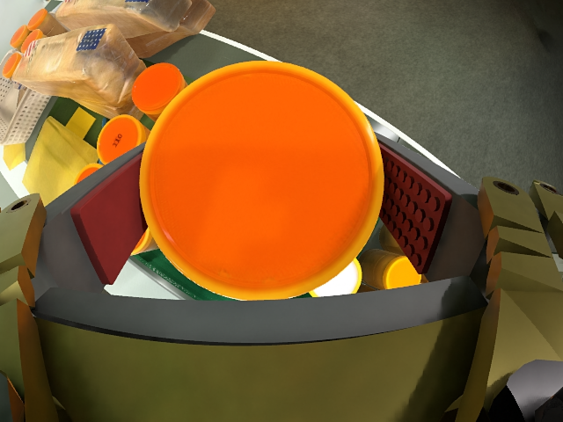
Query: Range to point <308, 270>?
[1] 12 cm
[2] 7 cm
[3] 20 cm
[4] 33 cm
Result: 2
Query: Which is the more faraway one, point <486, 321> or point <237, 150>?
[1] point <237, 150>
[2] point <486, 321>
Result: 1
Query: At what distance from the camera does point <420, 319> appear?
[1] 1 cm
[2] 2 cm
Result: 2
Query: closer to camera: point <102, 83> or point <79, 117>?
[1] point <102, 83>
[2] point <79, 117>
Result: 1
Query: Distance of point <41, 134> from the lens?
[1] 58 cm
[2] 41 cm
Result: 2
